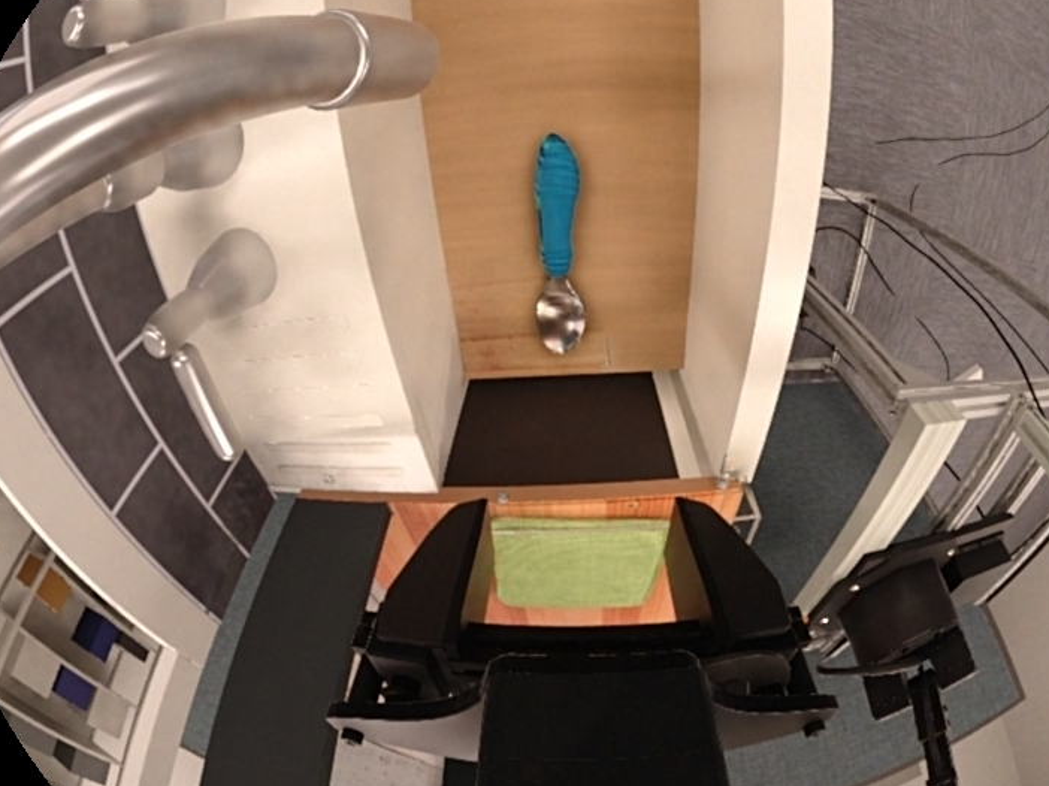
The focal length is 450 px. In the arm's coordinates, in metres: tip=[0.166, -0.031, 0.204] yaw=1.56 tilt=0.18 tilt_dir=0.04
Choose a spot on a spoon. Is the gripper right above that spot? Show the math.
Spoon: at (567, 332)
Spot straight below the gripper: (570, 264)
Error right in the image: about -0.003 m
Error up in the image: about -0.046 m
Image right, in the arm's axes = (cos(yaw), sin(yaw)) = (cos(1.56), sin(1.56)) = (0.011, 1.000)
Image up, in the arm's axes = (-sin(yaw), cos(yaw)) = (-1.000, 0.011)
Move = error right * image right + error up * image up = -0.003 * (0.011, 1.000) + (-0.046) * (-1.000, 0.011) = (0.046, -0.004) m
Target = tip + move = (0.166, -0.031) + (0.046, -0.004) = (0.212, -0.035) m
Length of the move = sqrt(0.046^2 + (-0.004)^2) = 0.046 m
Lined up (within 0.02 m)? 0.046 >= 0.02, so no
